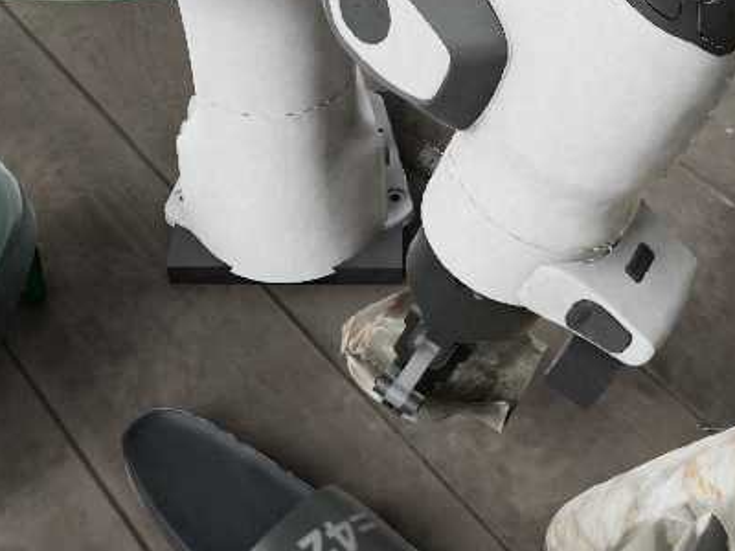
Q: What's the distance from my viewpoint to the black slide sandal @ (203, 476)?
A. 76.1 centimetres
B. 163.7 centimetres
A: A
Q: What's the distance from my viewpoint to the point at (605, 460)?
A. 244.2 centimetres
B. 167.7 centimetres
C. 79.0 centimetres
D. 115.1 centimetres
A: C
Q: What's the distance from my viewpoint to the point at (631, 357)?
A. 17.4 centimetres
B. 55.8 centimetres
C. 9.7 centimetres
D. 31.1 centimetres
A: B
Q: What's the distance from my viewpoint to the point at (315, 469)?
A. 46.7 centimetres
B. 79.0 centimetres
C. 27.6 centimetres
D. 133.8 centimetres
A: B
Q: What's the distance from my viewpoint to the point at (623, 48)?
A. 26.0 centimetres
B. 44.3 centimetres
C. 75.4 centimetres
A: B
Q: What's the distance from my viewpoint to the point at (57, 252)?
A. 290.6 centimetres
B. 93.0 centimetres
C. 198.8 centimetres
D. 136.0 centimetres
A: B
